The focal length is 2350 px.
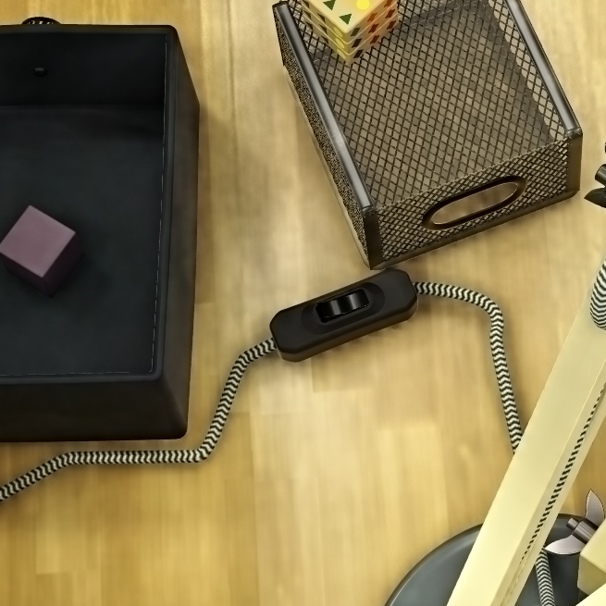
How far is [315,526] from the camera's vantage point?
99.0cm

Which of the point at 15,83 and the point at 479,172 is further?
the point at 15,83

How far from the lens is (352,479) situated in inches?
39.24

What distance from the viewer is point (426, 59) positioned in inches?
39.36

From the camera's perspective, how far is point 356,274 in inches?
40.62

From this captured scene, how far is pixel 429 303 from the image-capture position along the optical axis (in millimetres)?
1024

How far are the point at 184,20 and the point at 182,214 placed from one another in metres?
0.13

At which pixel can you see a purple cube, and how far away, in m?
(35,245), 1.011 m

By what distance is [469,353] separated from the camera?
1013mm

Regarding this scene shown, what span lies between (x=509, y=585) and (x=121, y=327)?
0.38 meters

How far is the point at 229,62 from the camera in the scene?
107.6 centimetres

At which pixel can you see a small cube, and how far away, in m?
[352, 11], 0.977 m

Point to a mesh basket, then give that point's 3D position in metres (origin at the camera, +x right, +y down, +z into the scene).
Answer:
(408, 105), at (0.045, -0.083, 0.994)

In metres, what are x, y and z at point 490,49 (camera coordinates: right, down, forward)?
(0.080, -0.108, 0.999)

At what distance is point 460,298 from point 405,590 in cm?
13.1

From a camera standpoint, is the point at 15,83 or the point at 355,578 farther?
the point at 15,83

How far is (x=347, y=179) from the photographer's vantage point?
98.2cm

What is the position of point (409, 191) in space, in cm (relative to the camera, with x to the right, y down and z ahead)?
(4.4, -4.6, 97.8)

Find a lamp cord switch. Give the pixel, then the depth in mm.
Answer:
(335, 312), 1002 mm

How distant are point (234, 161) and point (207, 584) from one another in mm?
195
